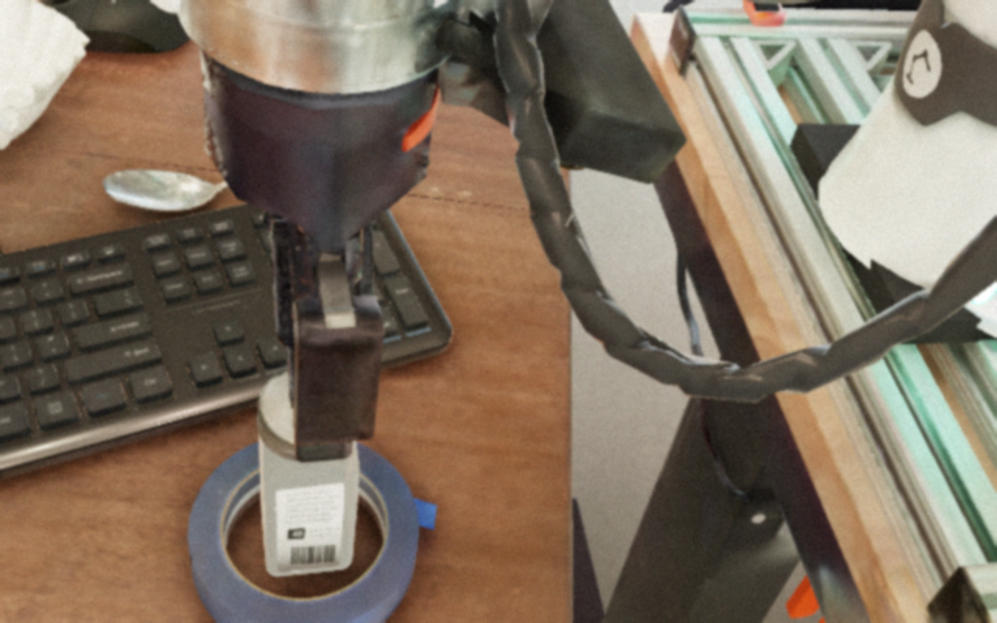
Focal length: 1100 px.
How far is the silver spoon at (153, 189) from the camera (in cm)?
66.4
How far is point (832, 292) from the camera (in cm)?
61.9
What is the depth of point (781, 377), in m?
0.294
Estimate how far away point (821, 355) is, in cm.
29.2
